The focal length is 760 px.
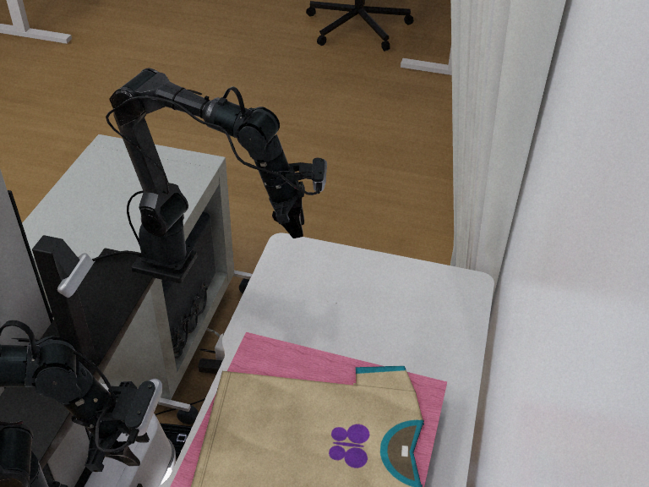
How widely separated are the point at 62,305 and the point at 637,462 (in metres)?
1.148

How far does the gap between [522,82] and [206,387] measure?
149.8cm

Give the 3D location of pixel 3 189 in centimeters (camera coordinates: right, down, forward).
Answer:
(-56.4, -9.4, 134.3)

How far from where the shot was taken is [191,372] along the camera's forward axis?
2625 mm

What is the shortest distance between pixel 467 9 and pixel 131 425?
1216 millimetres

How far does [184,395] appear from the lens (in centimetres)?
255.4

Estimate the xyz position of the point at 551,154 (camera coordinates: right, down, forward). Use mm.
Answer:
(389, -153, 1307)

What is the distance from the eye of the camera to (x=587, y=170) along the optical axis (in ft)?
2.796

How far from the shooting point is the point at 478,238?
79.65 inches

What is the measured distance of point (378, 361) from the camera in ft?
5.694

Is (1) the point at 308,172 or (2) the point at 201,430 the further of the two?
(2) the point at 201,430

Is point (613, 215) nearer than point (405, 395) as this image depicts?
Yes

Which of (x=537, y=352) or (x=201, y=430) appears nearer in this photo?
(x=537, y=352)

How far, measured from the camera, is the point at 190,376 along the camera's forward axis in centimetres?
261.1

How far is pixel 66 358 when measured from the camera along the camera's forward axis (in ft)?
3.431

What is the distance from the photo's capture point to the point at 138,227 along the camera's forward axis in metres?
2.229

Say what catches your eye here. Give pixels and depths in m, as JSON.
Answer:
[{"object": "board", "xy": [260, 355], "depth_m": 1.647}]

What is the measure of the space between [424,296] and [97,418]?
983 millimetres
